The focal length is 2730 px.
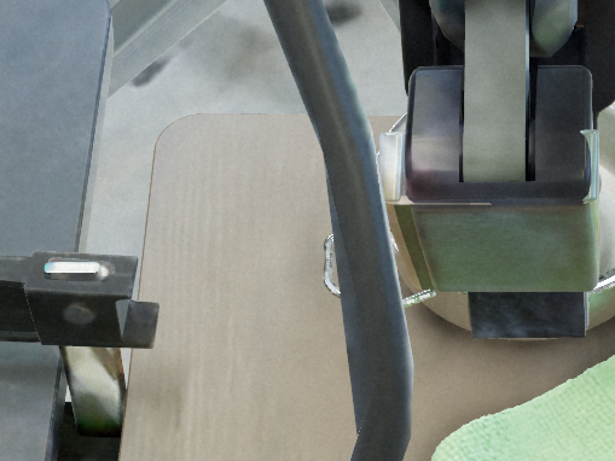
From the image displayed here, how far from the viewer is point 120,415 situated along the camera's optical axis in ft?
2.871

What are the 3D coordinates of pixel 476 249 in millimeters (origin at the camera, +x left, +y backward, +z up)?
(-26, -421, -3)

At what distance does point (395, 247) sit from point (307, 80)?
1.989ft

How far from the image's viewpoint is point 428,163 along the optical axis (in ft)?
1.304

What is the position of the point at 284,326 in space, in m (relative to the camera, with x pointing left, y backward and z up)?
(0.007, -0.873, -0.031)

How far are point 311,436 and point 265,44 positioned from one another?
1.112 m

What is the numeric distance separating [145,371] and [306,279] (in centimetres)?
6.2

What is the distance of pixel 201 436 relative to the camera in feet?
2.776

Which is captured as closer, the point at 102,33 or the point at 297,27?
the point at 297,27

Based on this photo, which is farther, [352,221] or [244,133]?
[244,133]

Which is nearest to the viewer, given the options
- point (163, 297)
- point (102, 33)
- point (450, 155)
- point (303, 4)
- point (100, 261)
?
point (303, 4)

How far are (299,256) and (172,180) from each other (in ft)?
0.180

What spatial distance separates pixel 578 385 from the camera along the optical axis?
0.849 metres

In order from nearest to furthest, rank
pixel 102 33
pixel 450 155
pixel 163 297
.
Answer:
pixel 450 155 → pixel 163 297 → pixel 102 33

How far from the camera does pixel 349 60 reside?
192.4 cm

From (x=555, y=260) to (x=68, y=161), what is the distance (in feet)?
1.651

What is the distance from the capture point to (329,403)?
0.852 meters

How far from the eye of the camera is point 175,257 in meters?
0.894

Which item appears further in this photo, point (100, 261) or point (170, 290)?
point (170, 290)

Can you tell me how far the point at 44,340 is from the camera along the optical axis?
33.01 inches

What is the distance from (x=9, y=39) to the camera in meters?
0.952

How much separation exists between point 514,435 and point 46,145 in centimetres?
19.5

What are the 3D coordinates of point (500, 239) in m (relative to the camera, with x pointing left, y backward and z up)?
(-0.029, -0.415, -0.001)
